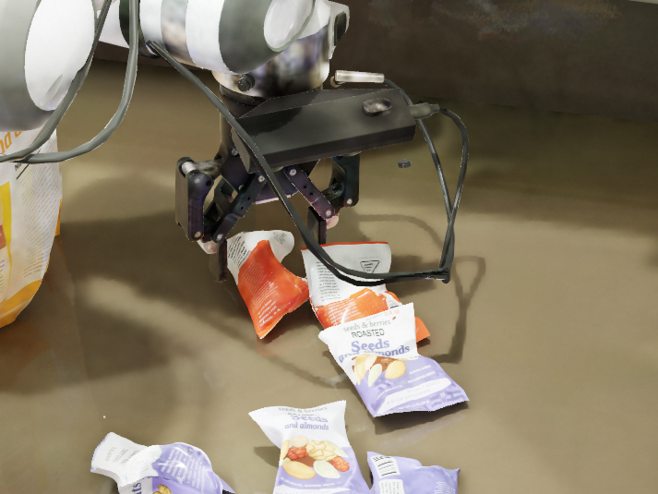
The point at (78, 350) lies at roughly 1.70 m from the camera.
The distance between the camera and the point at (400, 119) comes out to 1.58 m.
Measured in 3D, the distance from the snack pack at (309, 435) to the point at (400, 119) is 0.24 m.
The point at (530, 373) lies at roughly 1.68 m from the camera.
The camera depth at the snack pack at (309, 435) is 1.58 m.
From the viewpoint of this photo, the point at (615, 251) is 1.78 m away.
